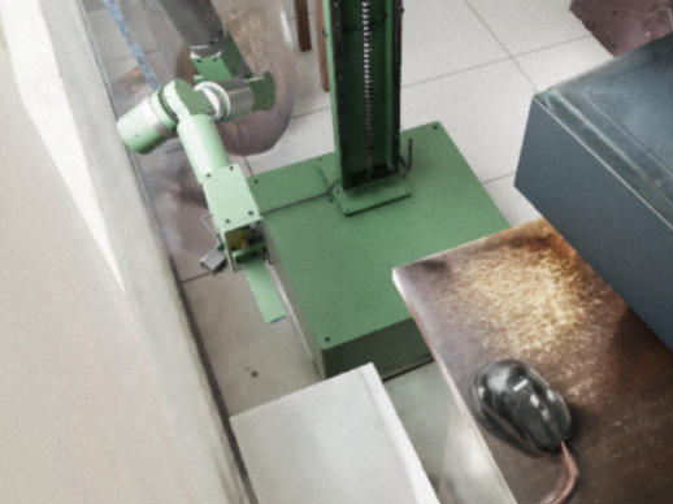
What's the distance from my viewpoint to the white rectangular slab at pixel (x=321, y=439) in inches? Leave out the unit.

45.3

Find the true width of the black mouse at pixel (x=537, y=420). Give it in inches. Leave out the unit.

2.6

What is the depth value of the black mouse at pixel (x=537, y=420) in inches? Leave out the unit.

32.7

The black mouse at pixel (x=537, y=420): how long in inches? Leave out the unit.

4.8

